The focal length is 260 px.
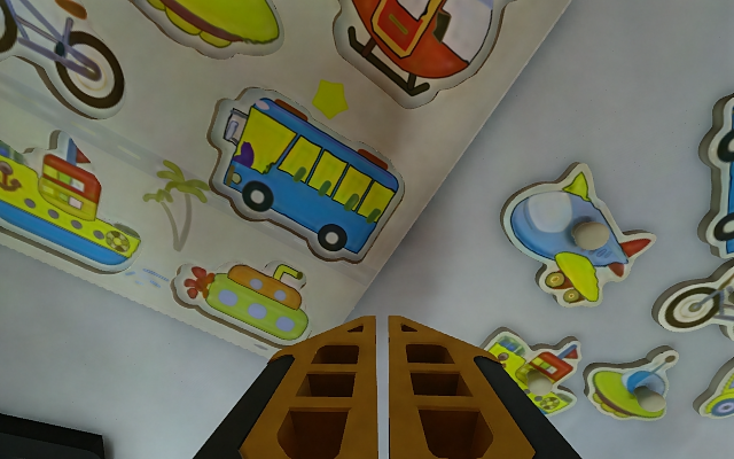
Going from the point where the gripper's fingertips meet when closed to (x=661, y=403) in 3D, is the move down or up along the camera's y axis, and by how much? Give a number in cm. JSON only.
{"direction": "down", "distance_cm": 6.3}

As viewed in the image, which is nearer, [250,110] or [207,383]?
[250,110]

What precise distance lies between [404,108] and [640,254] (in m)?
0.129

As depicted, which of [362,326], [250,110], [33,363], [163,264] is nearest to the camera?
[362,326]

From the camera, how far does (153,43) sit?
9.4 cm

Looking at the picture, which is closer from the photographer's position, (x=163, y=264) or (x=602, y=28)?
(x=602, y=28)

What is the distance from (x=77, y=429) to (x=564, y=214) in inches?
13.66

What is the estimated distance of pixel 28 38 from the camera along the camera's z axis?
9.7cm

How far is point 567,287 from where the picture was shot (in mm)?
130

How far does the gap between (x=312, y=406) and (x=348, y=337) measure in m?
0.026

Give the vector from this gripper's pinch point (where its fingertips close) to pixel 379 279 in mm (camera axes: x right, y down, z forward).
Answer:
(1, -8, 43)

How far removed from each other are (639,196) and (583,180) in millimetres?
31

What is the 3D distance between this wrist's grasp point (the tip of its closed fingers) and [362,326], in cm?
1.4

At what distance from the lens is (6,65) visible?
0.098 metres

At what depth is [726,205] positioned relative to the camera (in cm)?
11.3

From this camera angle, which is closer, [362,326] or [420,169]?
[362,326]

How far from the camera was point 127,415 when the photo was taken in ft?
0.608

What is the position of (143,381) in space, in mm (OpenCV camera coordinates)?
(-146, 99, 171)

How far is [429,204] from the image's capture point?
0.395 feet

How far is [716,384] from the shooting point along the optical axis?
6.05 inches

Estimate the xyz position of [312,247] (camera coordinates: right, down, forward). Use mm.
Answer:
(-26, 9, 126)

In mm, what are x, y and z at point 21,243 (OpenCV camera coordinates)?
(-168, 7, 127)

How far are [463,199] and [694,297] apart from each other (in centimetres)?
12.9

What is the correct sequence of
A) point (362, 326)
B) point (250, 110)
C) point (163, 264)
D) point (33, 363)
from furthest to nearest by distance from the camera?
point (33, 363) > point (163, 264) > point (250, 110) > point (362, 326)

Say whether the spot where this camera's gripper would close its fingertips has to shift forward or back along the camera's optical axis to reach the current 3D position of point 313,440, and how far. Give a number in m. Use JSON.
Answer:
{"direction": "back", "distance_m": 0.043}

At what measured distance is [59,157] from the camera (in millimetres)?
114

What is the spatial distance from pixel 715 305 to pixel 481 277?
0.386 feet
